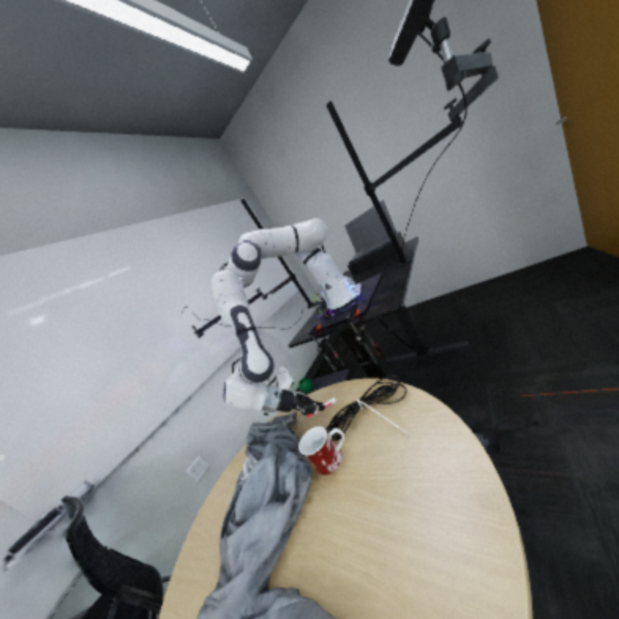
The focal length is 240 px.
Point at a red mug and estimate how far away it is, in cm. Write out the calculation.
Pixel: (308, 446)
Edge pixels: (298, 448), (340, 452)
Size in pixels = √((340 - 298)² + (452 - 448)²) = 42 px
True size ≈ 12.3 cm
Depth = focal length × true size / size in pixels = 240 × 12.3 / 42 = 70.3 cm
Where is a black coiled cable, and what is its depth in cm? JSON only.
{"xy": [378, 393], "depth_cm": 78.2}
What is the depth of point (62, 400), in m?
1.25
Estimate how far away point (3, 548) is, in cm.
102.1
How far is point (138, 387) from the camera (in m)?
1.50
